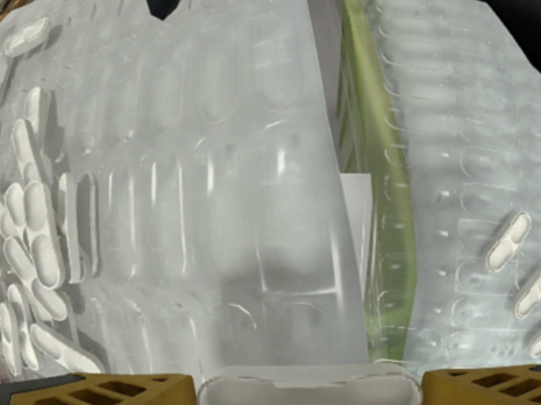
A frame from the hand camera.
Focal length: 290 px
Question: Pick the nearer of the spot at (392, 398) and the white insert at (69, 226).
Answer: spot at (392, 398)

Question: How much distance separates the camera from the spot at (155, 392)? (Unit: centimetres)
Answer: 5.7

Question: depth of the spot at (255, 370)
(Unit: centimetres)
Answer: 8.0

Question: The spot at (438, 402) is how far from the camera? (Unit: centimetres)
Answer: 6.0

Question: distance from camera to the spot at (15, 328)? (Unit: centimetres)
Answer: 13.8

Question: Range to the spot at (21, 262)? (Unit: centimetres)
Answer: 14.1

